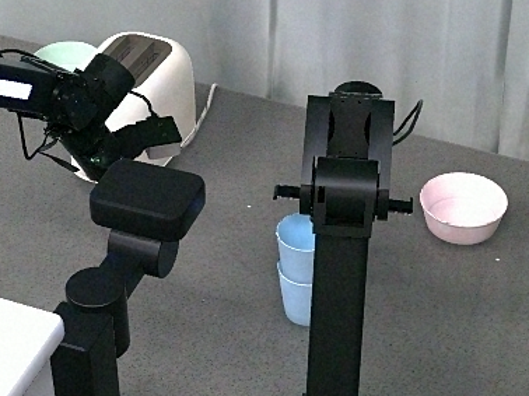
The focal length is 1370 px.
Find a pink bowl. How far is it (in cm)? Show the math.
Pixel: (462, 210)
Edge pixels: (422, 208), (506, 208)
Apparent size = 506 - 422 = 84 px
Actual size ≈ 11.8 cm
Depth = focal length · actual size / apparent size = 1370 · 11.8 / 84 = 192.5 cm
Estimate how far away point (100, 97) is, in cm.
164.7
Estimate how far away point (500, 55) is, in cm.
205.4
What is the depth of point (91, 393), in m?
1.368
